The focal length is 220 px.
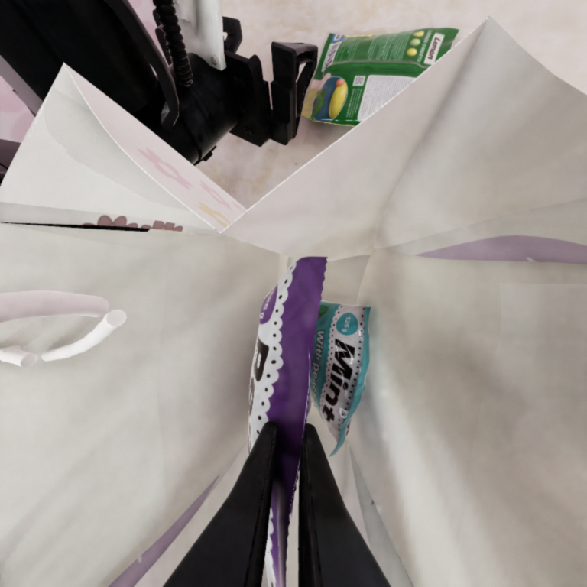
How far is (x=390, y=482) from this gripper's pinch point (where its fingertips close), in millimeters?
110

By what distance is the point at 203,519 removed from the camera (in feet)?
0.46

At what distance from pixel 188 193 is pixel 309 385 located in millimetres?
71

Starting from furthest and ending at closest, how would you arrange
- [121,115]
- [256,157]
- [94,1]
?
[256,157] > [94,1] > [121,115]

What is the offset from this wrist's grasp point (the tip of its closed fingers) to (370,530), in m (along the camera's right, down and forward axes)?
(0.053, 0.099, 0.056)

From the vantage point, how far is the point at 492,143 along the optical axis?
4.9 centimetres

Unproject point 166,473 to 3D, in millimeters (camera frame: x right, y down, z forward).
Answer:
(-68, 96, 117)

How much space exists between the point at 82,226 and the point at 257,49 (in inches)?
15.09

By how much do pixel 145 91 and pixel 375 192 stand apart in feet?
0.51

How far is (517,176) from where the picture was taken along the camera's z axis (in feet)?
0.17

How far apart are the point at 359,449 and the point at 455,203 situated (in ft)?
0.72

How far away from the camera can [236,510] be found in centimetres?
5.0

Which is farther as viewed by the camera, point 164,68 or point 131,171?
point 164,68

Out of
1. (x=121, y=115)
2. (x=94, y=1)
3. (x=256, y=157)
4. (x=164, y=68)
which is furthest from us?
(x=256, y=157)

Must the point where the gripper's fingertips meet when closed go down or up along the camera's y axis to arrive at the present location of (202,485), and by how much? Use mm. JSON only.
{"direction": "down", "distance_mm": 69}

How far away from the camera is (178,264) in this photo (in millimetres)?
122

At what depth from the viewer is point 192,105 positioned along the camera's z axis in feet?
0.56

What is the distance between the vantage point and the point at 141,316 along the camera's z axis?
0.10 m

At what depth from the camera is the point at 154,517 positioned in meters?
0.11

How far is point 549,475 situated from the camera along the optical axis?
6.4 centimetres

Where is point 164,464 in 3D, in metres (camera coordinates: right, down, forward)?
(-0.068, 0.090, 0.117)

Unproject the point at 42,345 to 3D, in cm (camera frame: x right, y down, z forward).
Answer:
(-7.9, 1.6, 6.9)

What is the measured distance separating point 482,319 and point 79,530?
0.18 m

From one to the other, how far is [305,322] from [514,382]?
0.261 feet

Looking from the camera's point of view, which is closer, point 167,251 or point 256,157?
point 167,251

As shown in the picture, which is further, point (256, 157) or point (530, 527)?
point (256, 157)

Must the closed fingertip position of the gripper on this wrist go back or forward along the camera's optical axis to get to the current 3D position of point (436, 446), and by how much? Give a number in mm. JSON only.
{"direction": "forward", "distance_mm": 23}
